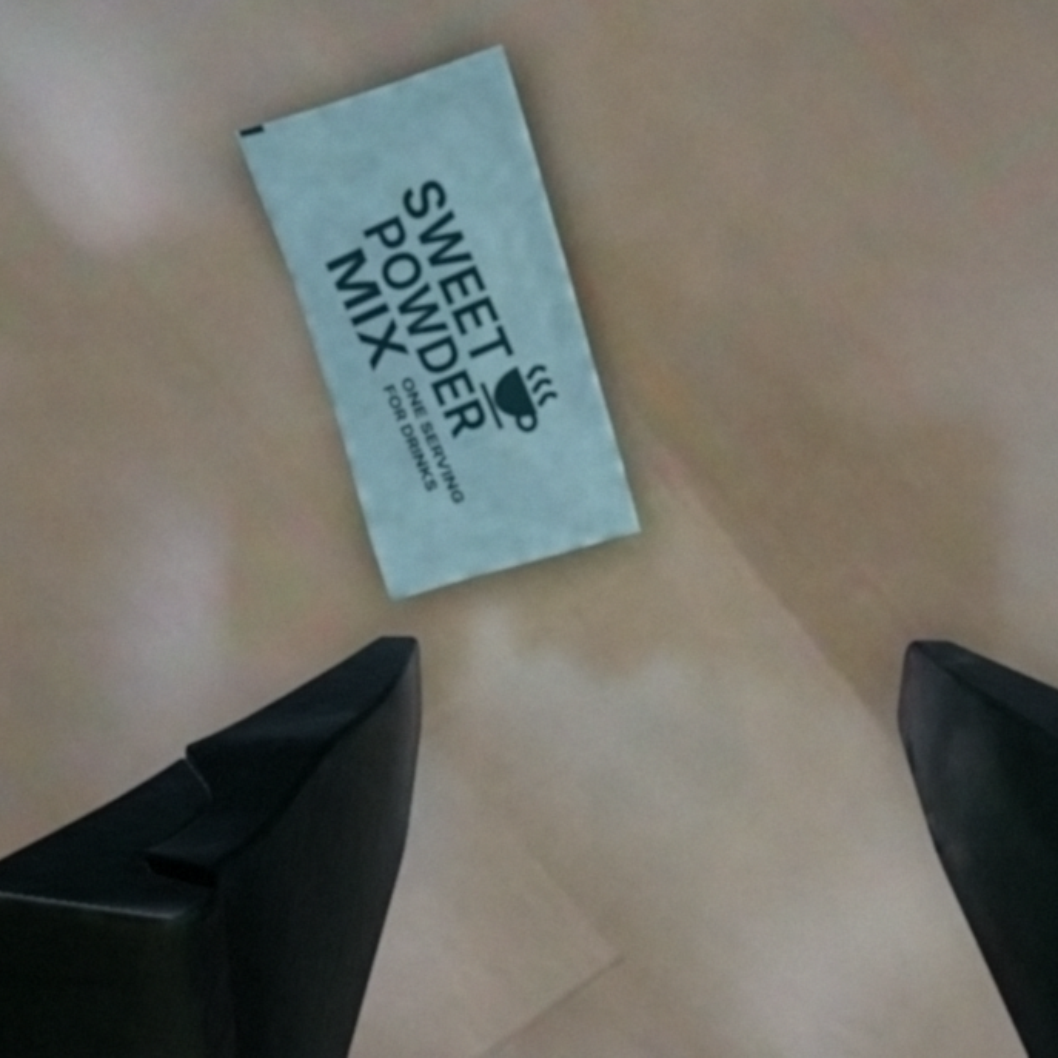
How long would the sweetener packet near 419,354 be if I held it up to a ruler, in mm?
60

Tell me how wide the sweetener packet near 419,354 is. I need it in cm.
3.3

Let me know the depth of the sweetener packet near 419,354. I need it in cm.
12.6

